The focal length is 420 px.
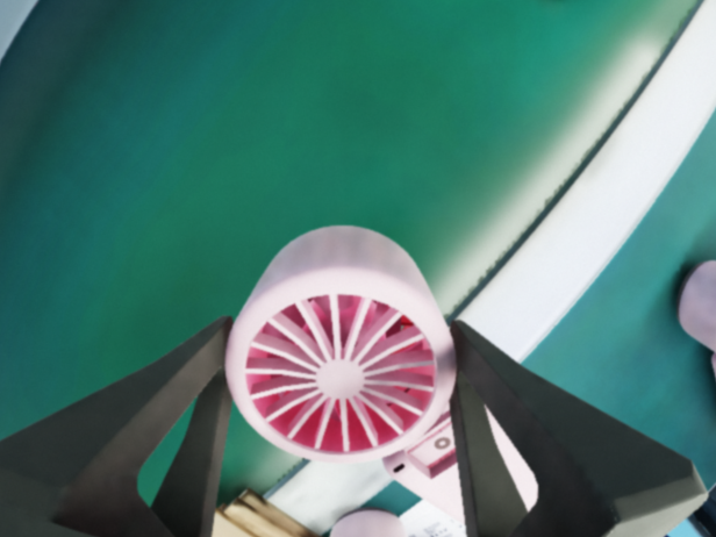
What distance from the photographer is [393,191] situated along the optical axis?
25.4cm

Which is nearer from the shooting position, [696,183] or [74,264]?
[696,183]

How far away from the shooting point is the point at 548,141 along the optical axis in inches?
9.57

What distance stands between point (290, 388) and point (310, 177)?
0.571 feet

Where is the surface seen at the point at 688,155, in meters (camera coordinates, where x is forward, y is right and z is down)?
(0.228, 0.239, -0.081)

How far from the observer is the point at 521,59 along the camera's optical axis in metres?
0.234

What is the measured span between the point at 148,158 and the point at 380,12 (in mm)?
184

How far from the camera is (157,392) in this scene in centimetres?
6.6

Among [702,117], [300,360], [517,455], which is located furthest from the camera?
[702,117]

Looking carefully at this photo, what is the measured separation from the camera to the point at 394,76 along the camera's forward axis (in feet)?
0.789

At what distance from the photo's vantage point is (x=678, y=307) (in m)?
0.241

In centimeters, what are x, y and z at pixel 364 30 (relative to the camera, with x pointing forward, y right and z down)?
(23.6, 0.4, -15.1)

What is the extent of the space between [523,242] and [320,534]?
0.901ft

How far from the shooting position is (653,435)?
272mm

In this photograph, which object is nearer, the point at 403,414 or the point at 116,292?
the point at 403,414

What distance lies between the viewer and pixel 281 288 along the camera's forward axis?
94mm

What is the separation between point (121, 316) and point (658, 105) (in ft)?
1.376
